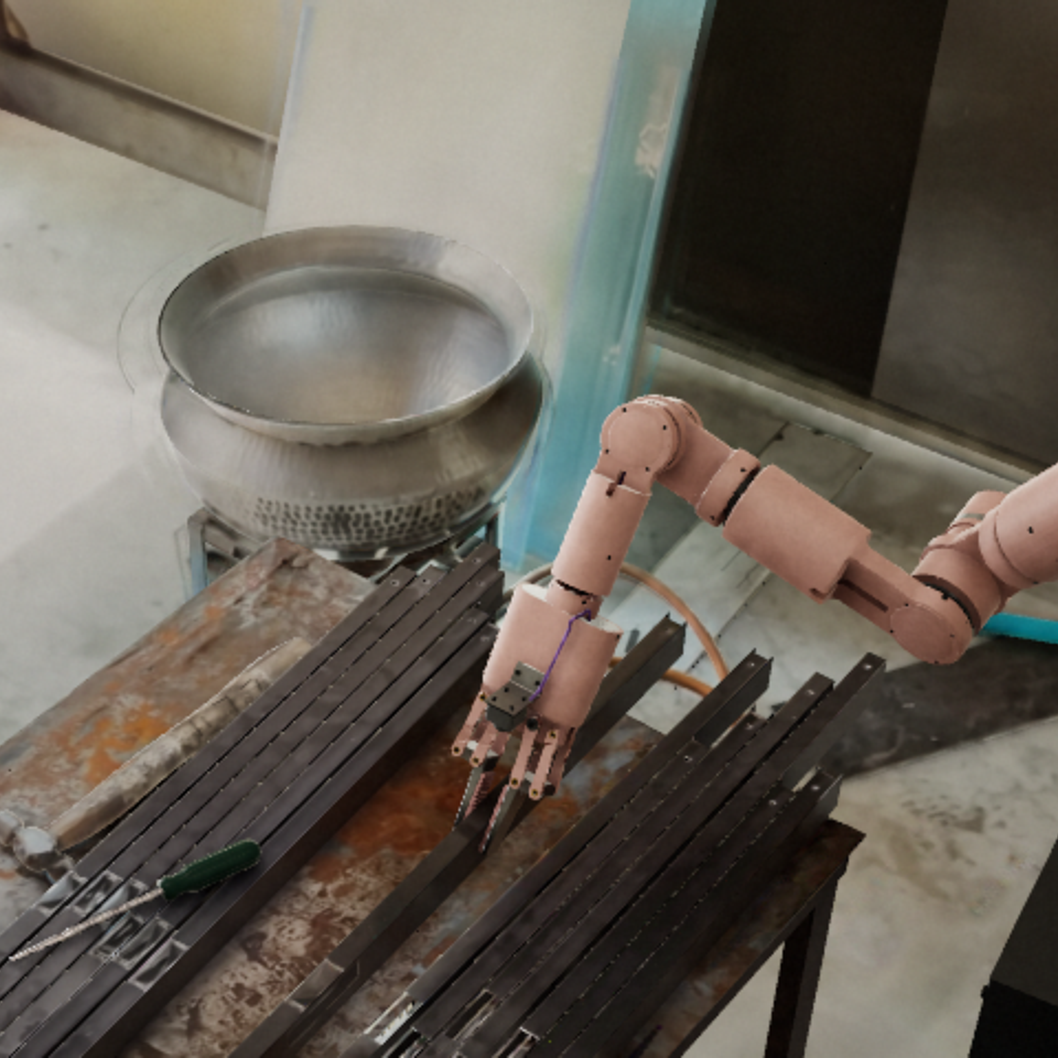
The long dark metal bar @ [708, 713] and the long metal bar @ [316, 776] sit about 0.33 metres from each other.
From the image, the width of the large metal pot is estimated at 0.44 metres.
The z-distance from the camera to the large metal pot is 3.37 metres.
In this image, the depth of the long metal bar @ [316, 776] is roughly 2.14 metres.
